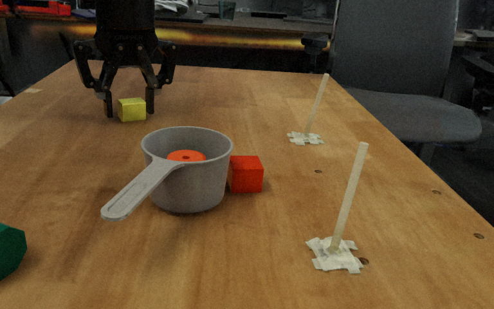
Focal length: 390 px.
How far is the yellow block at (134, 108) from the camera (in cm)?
56.5
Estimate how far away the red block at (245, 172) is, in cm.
43.2
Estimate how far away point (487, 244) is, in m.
0.36
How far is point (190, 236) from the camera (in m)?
0.34
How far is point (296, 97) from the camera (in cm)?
75.1
